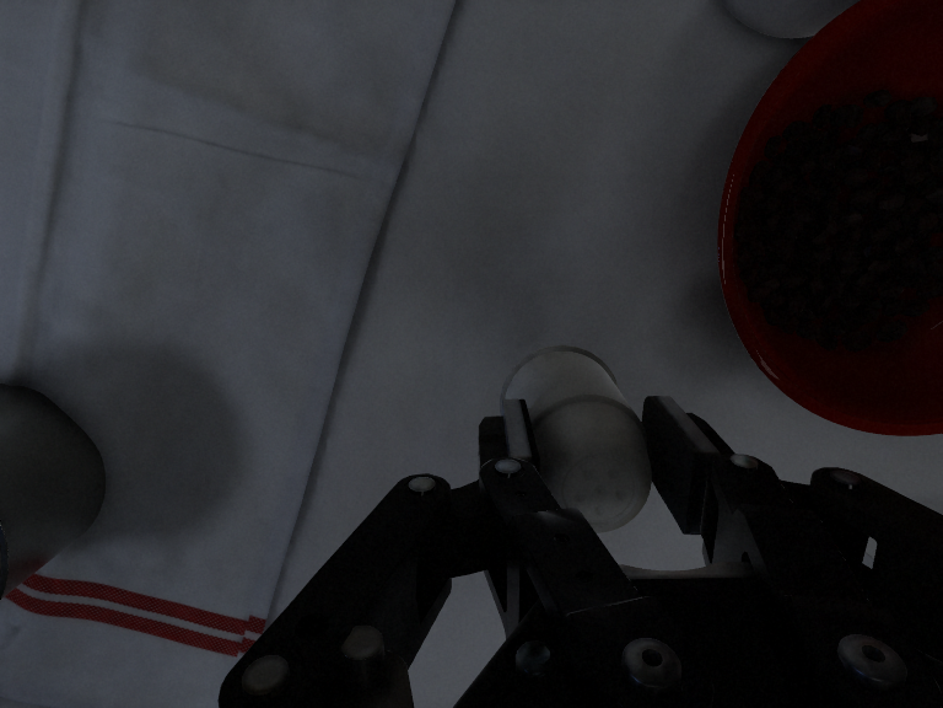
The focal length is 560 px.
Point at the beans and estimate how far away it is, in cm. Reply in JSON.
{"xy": [909, 275], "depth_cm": 25.1}
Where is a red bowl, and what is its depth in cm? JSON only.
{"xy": [846, 381], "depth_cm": 23.8}
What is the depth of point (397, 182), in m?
0.252
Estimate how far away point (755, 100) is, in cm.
24.4
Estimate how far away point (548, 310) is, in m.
0.265
